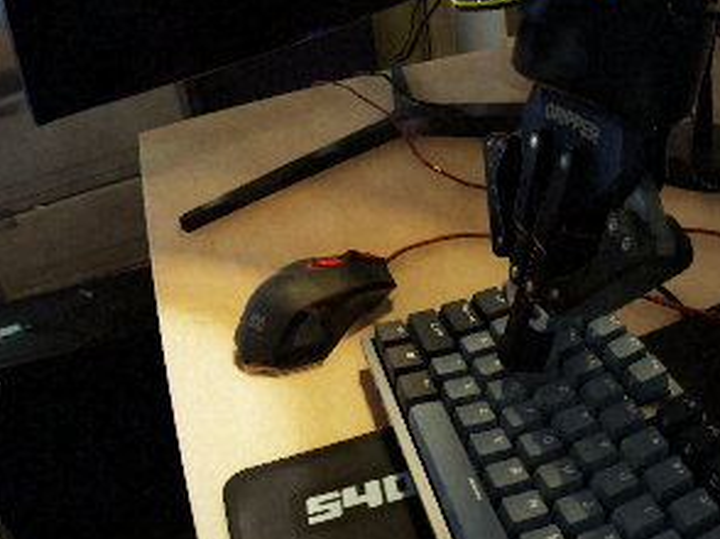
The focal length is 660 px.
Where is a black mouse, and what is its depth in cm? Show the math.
Position in the image: (312, 329)
Edge pixels: (276, 271), (341, 340)
Apparent span = √((341 - 276)² + (340 - 271)²) = 95 px
True span ≈ 5.8 cm
Distance = focal length × true span / apparent span = 660 × 5.8 / 95 = 40.3 cm
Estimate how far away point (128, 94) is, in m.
0.547
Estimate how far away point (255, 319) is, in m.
0.389
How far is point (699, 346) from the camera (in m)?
0.334
